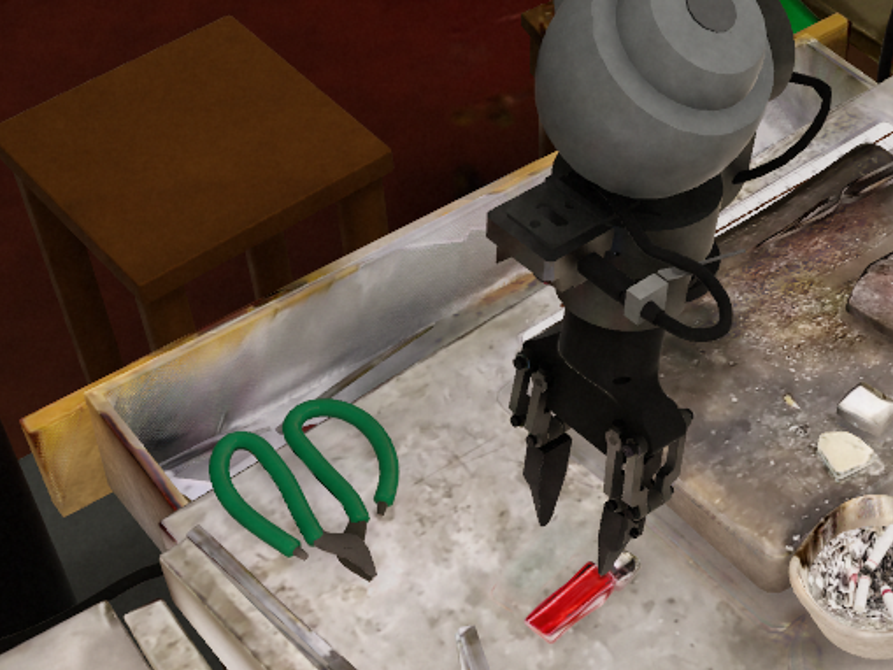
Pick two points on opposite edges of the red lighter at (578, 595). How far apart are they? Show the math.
Real span ≈ 7.4 cm
Edge pixels: (533, 631), (633, 554)
Span in the image = √((633 − 533)² + (631 − 554)²) = 126 px
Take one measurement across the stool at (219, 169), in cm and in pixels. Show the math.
Real span ≈ 39.9 cm
Edge pixels: (42, 254), (345, 110)
Span in the image = √((345 − 42)² + (254 − 110)²) = 335 px
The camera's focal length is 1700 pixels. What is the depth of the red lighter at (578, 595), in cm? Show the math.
Distance = focal length × real span ÷ span in the image = 1700 × 7.4 ÷ 126 = 99.8 cm
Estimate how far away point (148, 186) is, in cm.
180.3
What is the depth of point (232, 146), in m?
1.84
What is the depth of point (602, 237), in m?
0.71
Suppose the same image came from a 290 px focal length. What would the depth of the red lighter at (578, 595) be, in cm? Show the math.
Distance = focal length × real span ÷ span in the image = 290 × 7.4 ÷ 126 = 17.0 cm
